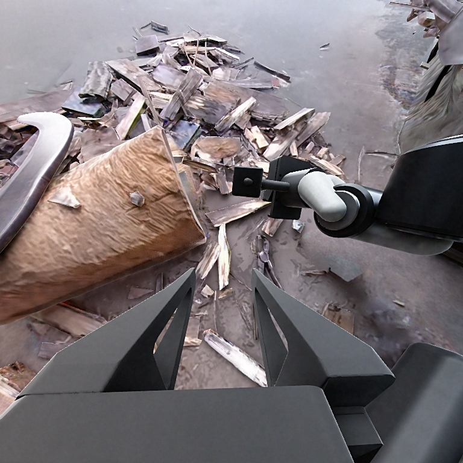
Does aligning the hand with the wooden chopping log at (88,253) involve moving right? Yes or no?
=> no
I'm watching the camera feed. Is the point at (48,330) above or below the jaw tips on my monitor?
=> below
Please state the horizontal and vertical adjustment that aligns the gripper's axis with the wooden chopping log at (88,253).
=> left by 169 mm, then down by 17 mm
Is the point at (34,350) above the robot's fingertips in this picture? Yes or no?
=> no
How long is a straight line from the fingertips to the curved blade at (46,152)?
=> 303 mm
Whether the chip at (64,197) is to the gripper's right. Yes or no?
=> no
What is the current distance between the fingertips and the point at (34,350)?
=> 389 mm
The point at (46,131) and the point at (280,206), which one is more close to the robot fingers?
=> the point at (280,206)
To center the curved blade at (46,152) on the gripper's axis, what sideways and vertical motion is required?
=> left by 249 mm, then up by 99 mm
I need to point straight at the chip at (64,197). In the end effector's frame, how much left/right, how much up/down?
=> left by 200 mm, then up by 45 mm
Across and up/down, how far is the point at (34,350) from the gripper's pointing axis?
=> left by 328 mm, then down by 203 mm
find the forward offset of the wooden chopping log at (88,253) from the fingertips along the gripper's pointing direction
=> 61 mm
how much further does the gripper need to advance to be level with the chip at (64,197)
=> 95 mm
